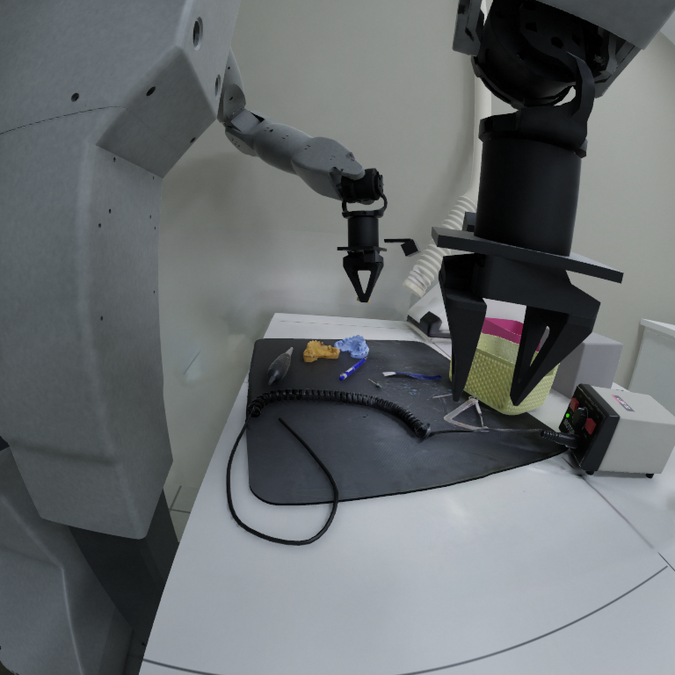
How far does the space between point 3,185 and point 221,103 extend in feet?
1.986

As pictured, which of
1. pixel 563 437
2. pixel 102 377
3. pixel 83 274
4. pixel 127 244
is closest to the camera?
pixel 83 274

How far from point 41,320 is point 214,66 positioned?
0.993ft

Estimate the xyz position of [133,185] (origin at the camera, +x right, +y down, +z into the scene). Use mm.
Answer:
(-196, -146, 262)

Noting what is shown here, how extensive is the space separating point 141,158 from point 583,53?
1.153ft

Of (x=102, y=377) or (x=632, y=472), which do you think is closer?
(x=102, y=377)

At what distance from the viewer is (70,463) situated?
9.71 inches

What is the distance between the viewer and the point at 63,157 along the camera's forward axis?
0.558 feet

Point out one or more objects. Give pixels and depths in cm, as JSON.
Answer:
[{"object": "motor control box", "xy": [598, 422], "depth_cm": 29.3}, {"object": "black coiled cord", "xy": [408, 420], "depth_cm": 40.4}]

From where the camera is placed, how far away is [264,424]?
389 millimetres

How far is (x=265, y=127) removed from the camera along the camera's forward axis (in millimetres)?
664

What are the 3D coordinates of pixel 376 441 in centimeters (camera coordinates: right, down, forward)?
(4.5, 11.9, 37.4)

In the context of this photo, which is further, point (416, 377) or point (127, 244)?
point (416, 377)

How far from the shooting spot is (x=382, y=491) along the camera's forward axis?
289 millimetres

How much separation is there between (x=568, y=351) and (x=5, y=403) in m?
0.450

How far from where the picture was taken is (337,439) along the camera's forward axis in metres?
0.373

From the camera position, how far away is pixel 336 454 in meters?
0.343

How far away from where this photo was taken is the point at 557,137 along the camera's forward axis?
11.3cm
